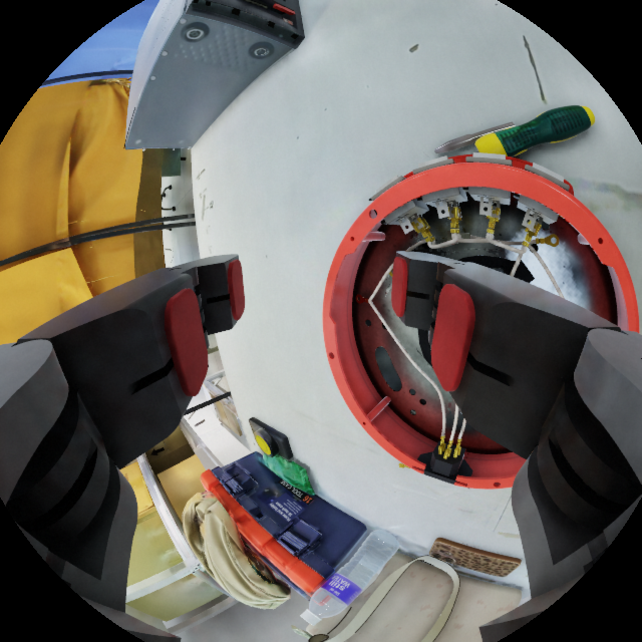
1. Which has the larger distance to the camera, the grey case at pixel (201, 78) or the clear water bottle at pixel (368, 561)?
Looks like the clear water bottle.
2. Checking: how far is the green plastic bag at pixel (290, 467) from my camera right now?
The camera is 45.5 cm from the green plastic bag at pixel (290, 467).
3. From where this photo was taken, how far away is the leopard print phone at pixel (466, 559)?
21.4 cm or so.
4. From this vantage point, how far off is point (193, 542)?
Roughly 33.3 cm.
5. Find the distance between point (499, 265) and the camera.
I'd estimate 12.7 cm.
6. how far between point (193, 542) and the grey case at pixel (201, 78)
They're about 81.5 cm apart.
